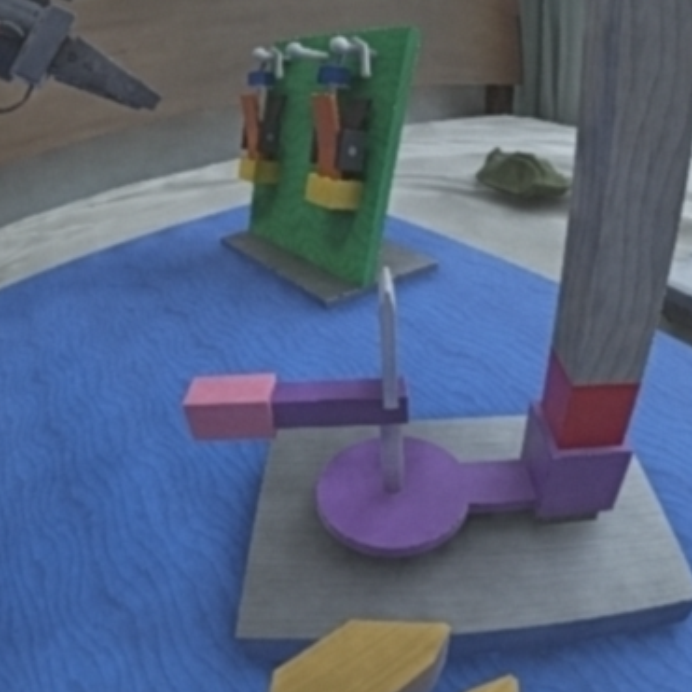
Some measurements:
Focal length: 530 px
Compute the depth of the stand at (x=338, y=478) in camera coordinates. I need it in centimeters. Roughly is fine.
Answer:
18 centimeters
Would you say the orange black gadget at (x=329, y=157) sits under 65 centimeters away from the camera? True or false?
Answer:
True
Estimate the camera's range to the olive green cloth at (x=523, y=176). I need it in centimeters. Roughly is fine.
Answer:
56 centimeters
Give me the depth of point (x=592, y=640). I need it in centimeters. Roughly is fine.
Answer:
14 centimeters
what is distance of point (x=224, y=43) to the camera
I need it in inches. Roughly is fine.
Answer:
35 inches
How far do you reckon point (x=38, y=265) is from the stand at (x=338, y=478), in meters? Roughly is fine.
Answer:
0.56 meters
